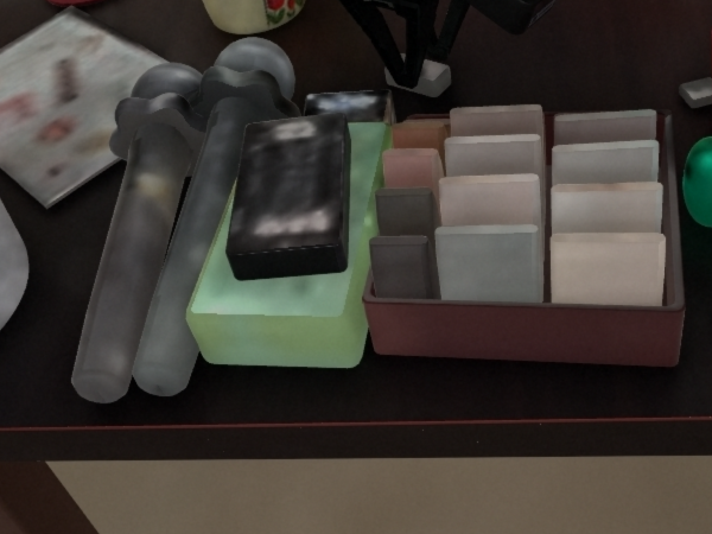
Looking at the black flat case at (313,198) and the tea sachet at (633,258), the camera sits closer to the tea sachet.
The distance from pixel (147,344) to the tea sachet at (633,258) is 23.2 cm.
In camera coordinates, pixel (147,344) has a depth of 45.3 cm.
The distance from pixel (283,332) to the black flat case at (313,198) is 7.0 cm.
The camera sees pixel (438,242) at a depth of 40.8 cm.
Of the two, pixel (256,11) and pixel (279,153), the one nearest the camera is pixel (279,153).
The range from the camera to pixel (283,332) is 44.3 cm.
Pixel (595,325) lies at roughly 41.3 cm from the camera.
